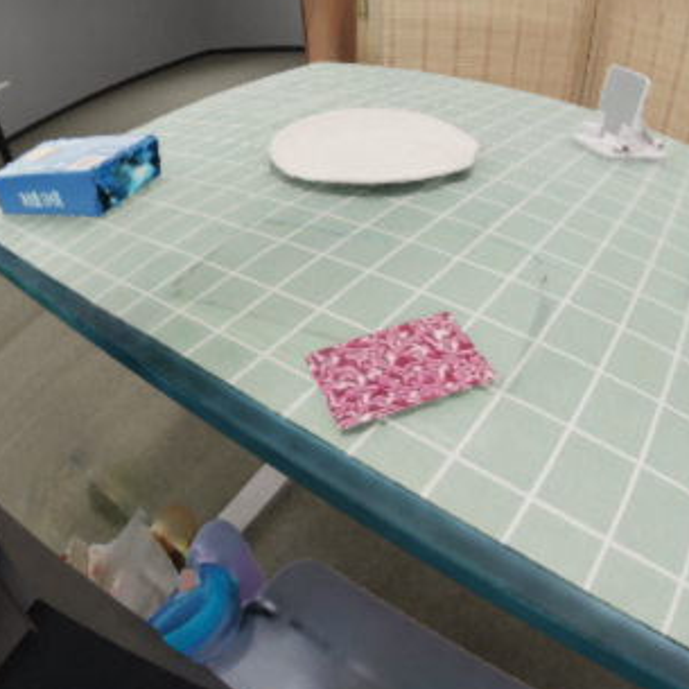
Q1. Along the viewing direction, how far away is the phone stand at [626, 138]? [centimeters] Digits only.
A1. 45.9

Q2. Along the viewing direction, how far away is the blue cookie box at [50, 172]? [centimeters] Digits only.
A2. 42.4

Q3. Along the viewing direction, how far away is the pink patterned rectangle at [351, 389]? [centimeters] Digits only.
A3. 24.5

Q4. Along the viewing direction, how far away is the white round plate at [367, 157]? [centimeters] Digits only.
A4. 46.2

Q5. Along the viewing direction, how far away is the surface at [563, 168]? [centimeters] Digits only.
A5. 44.8

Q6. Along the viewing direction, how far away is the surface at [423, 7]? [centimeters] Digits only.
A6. 80.7

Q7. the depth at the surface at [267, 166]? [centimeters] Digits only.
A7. 47.2

